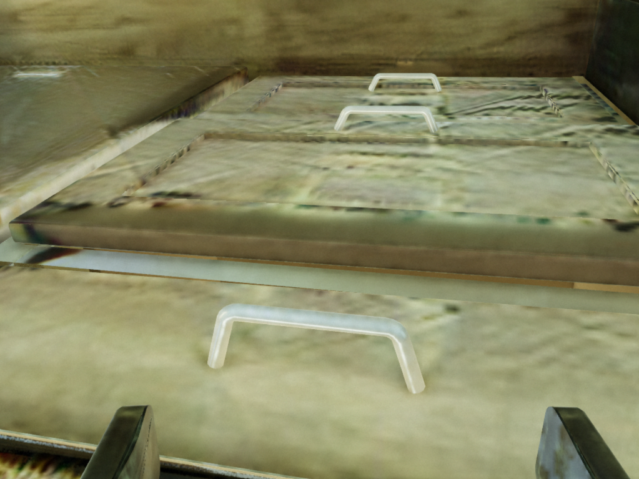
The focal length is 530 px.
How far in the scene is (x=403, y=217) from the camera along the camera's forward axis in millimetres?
353

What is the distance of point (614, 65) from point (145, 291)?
705 millimetres

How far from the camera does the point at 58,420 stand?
237 millimetres

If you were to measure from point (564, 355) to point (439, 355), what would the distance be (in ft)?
0.20

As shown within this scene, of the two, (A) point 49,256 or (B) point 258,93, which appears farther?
(B) point 258,93

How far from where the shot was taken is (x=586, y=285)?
1.739ft

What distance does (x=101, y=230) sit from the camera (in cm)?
36.2

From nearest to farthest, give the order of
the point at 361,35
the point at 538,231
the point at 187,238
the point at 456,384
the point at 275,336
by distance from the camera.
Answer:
the point at 456,384 → the point at 275,336 → the point at 538,231 → the point at 187,238 → the point at 361,35

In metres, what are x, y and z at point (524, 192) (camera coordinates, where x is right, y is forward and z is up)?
(0.152, 0.398, 0.035)

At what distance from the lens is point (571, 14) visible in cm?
84.4

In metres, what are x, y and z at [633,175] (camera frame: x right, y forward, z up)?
(0.235, 0.401, 0.048)

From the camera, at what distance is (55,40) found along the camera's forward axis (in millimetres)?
1046

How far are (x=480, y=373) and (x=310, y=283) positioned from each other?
11.7 cm

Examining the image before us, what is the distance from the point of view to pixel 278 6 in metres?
0.93

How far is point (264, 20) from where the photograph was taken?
0.95 meters

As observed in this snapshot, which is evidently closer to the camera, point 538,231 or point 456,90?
point 538,231

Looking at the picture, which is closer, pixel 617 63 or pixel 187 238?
pixel 187 238

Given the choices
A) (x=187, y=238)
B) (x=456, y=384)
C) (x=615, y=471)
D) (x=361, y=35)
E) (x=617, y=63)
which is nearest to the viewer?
(x=615, y=471)

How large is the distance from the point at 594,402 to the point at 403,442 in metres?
0.09

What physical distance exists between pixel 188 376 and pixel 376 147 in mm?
315

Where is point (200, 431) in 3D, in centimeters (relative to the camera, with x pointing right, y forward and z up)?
(-5.1, 22.8, -8.2)

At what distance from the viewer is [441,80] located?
2.584 ft

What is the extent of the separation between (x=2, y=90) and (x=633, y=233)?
0.82 m
